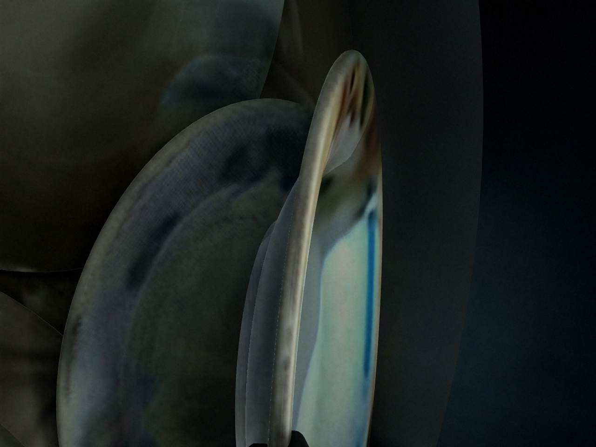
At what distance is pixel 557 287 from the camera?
0.640ft

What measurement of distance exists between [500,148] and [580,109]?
0.03m

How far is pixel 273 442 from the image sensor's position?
0.316ft

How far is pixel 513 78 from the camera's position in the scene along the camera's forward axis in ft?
0.63

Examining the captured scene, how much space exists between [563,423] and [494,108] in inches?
3.99

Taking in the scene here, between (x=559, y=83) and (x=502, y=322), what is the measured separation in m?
0.08

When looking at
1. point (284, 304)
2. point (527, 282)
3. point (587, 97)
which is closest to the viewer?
point (284, 304)

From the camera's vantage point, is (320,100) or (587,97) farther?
(587,97)

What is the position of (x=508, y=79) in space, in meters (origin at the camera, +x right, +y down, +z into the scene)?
(0.066, -0.045, 0.194)

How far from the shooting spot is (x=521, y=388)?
200 mm

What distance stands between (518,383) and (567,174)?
0.07 meters

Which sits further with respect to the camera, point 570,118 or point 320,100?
point 570,118

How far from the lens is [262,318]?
0.393ft

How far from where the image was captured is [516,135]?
0.20 m

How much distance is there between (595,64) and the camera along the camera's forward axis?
0.581 ft

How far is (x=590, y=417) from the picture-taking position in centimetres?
18.6

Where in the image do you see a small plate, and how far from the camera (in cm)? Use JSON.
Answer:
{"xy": [273, 276], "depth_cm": 12.0}

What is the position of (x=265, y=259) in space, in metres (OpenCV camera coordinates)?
(-0.007, 0.008, 0.130)
